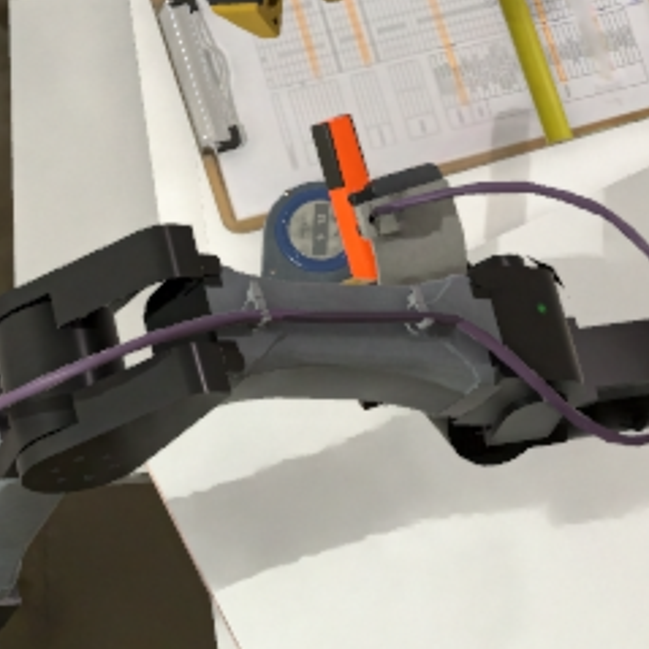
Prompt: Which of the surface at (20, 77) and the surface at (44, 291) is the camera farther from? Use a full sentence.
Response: Of the pair the surface at (20, 77) and the surface at (44, 291), the one farther out is the surface at (20, 77).

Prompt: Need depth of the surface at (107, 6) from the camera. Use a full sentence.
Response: The distance between the lens and the surface at (107, 6) is 2.24 metres.

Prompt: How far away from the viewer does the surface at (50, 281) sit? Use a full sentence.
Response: In camera coordinates, the surface at (50, 281) has a depth of 1.65 metres.

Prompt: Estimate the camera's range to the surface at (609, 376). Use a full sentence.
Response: The camera depth at the surface at (609, 376) is 1.82 metres.

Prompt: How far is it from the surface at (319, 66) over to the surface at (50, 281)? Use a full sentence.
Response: The surface at (319, 66) and the surface at (50, 281) sit about 0.53 metres from each other.

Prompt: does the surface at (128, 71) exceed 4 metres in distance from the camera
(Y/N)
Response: N

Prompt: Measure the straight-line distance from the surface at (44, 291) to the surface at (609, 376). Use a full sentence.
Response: The 3D distance between the surface at (44, 291) and the surface at (609, 376) comes to 0.34 metres.

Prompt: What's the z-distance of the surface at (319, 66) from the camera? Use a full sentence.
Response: The z-distance from the camera to the surface at (319, 66) is 2.15 metres.

